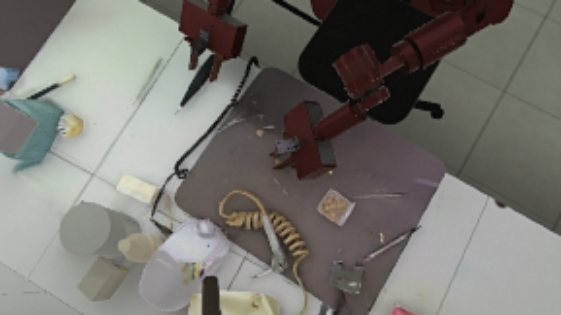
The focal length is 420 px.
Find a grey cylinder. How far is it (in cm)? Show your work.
Position in the image: (107, 230)
Edges: (97, 256), (102, 206)
Size in the image = √((102 - 97)² + (256 - 206)²) = 50 px
Physical size ≈ 9.2 cm
Depth = focal length × physical size / size in the image = 420 × 9.2 / 50 = 77.3 cm
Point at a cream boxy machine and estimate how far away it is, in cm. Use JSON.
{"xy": [247, 310], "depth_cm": 80.2}
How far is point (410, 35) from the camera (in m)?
0.723
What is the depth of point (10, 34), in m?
1.067
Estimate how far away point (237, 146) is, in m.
0.954
